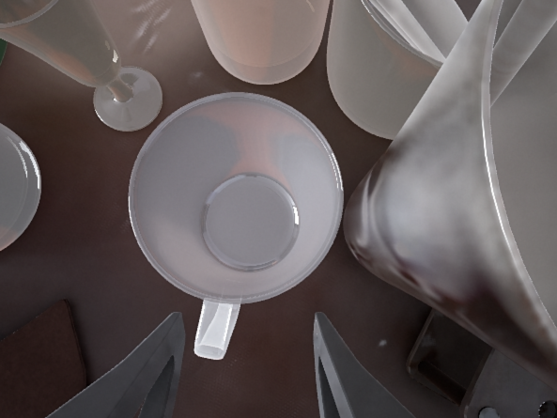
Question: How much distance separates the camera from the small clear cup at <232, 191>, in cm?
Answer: 20.5 cm

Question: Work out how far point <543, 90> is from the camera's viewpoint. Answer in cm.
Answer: 10.9 cm

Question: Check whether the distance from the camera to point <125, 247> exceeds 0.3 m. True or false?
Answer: false

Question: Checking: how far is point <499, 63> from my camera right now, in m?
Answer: 0.065 m

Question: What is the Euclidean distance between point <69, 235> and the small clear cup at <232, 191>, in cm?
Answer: 9.9 cm

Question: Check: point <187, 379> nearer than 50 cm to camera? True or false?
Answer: true

